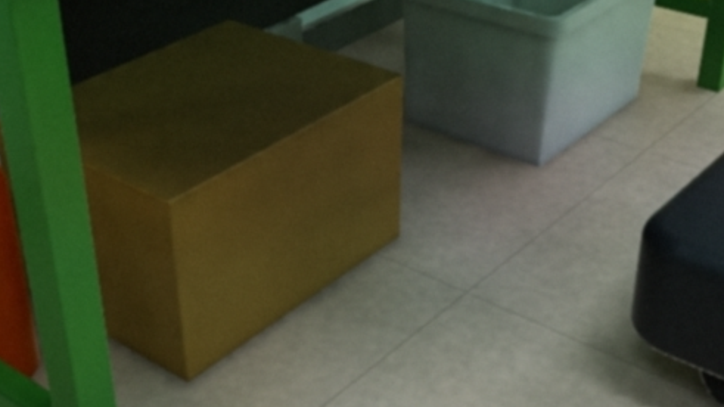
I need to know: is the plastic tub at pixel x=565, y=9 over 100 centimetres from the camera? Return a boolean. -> true
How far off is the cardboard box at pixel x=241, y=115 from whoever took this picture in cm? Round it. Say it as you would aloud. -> one hundred sixty-nine centimetres
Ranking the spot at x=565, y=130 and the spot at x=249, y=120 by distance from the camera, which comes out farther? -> the spot at x=565, y=130
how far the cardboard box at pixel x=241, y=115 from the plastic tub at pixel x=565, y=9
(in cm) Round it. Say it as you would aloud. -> one hundred two centimetres
